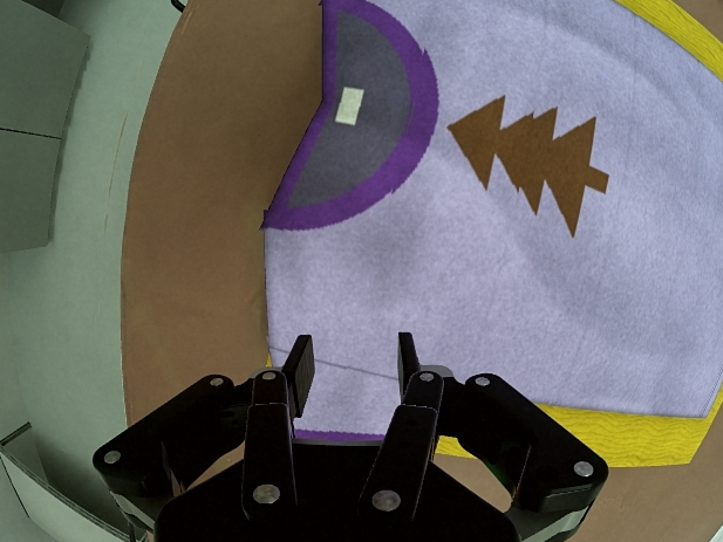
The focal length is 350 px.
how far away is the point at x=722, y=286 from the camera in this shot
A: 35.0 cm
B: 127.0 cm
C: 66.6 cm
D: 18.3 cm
D: 18.3 cm

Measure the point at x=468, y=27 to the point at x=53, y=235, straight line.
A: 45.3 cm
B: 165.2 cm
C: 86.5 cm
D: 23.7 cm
B: 165.2 cm

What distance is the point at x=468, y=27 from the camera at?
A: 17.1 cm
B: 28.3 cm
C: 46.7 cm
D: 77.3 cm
A: 17.1 cm

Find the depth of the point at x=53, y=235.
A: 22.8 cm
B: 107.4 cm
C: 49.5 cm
B: 107.4 cm

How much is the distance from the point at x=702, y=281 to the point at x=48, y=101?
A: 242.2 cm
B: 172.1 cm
B: 172.1 cm

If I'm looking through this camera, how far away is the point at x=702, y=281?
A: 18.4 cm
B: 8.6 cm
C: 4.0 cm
A: 18.4 cm

